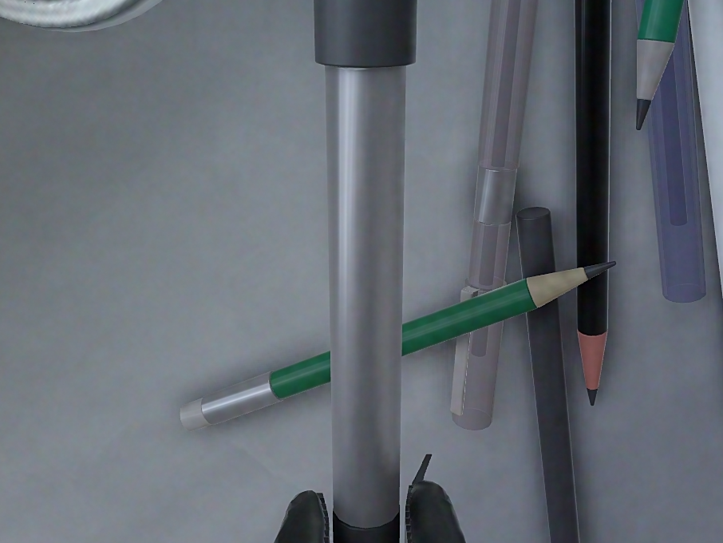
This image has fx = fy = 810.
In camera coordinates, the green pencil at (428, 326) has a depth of 172 millimetres.
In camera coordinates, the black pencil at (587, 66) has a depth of 154 millimetres.
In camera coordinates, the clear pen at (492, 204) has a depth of 166 millimetres.
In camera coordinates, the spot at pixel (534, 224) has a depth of 169 millimetres.
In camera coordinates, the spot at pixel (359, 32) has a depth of 77 millimetres.
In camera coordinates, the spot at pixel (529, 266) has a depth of 173 millimetres.
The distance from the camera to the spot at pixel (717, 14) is 148 millimetres.
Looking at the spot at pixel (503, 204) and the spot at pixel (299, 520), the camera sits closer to the spot at pixel (299, 520).
